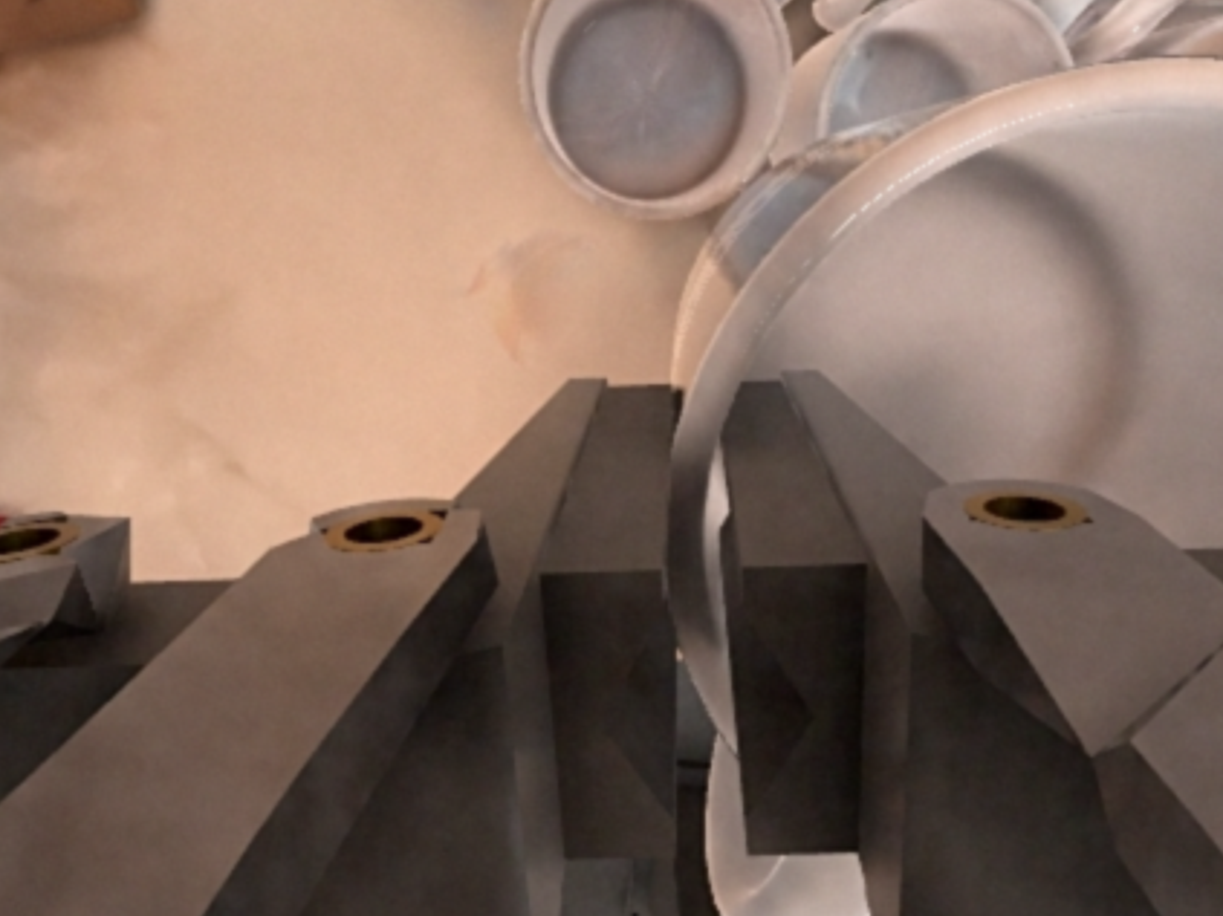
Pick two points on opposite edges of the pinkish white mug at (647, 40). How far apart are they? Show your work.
Physical size: about 7.7 cm
Endpoints: (535, 2), (792, 89)
Size in pixels = sqrt((792 - 535)^2 + (89 - 2)^2) = 271 px
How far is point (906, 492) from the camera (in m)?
0.068
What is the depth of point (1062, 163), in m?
0.138
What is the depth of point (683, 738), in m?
0.869
